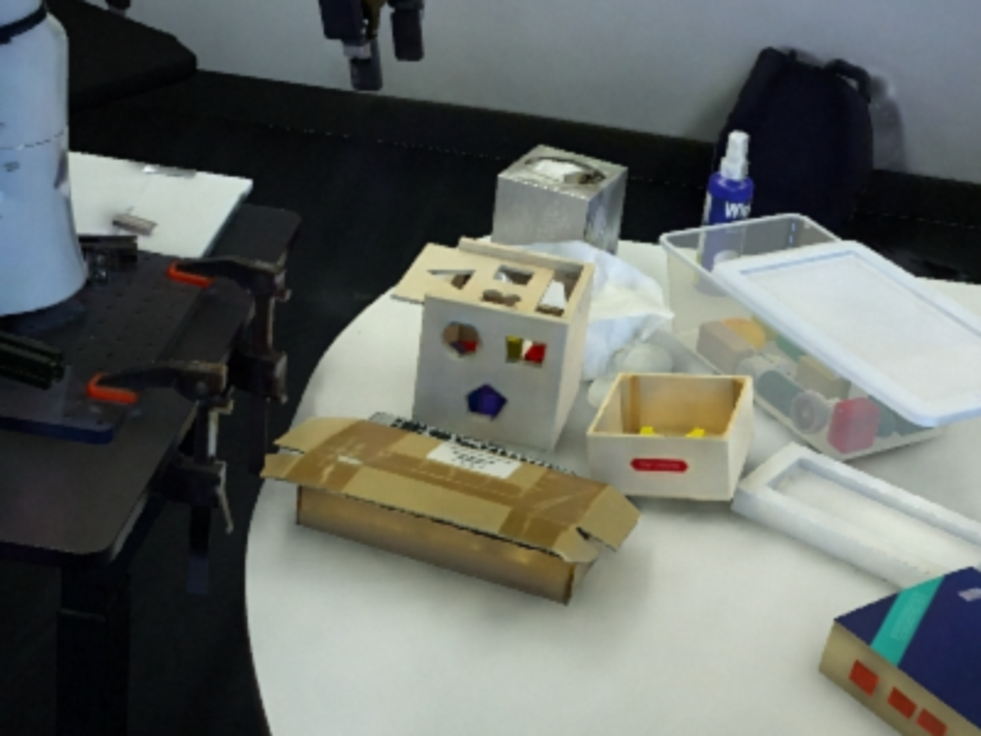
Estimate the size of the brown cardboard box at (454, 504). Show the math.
Physical size ≈ 28.5 cm
Opposite edges: (285, 453), (602, 549)
Size in pixels = √((602 − 285)² + (549 − 453)²) = 331 px
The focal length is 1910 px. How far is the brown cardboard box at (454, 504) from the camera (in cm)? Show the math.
Distance from the camera = focal length × physical size / size in pixels = 1910 × 28.5 / 331 = 164.5 cm
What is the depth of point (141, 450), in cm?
147.4
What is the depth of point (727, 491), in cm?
173.1
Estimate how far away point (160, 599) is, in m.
2.77
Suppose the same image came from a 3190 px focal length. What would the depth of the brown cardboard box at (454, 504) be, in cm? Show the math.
Distance from the camera = focal length × physical size / size in pixels = 3190 × 28.5 / 331 = 274.7 cm
